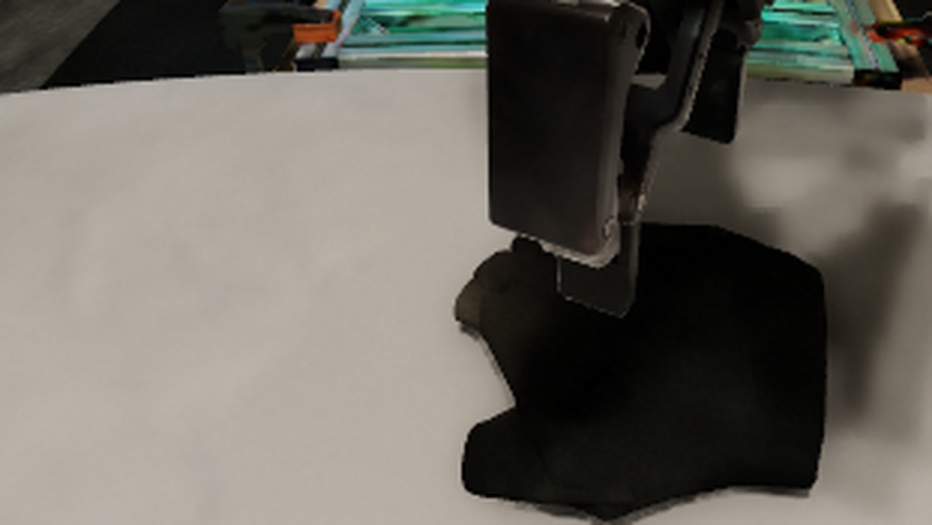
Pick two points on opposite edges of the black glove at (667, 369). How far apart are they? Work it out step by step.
Physical size: about 11.7 cm
Endpoints: (506, 378), (826, 361)
Size in pixels = sqrt((826 - 506)^2 + (378 - 361)^2) = 320 px
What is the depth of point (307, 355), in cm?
33.9
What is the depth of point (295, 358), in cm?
33.8
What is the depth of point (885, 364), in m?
0.316
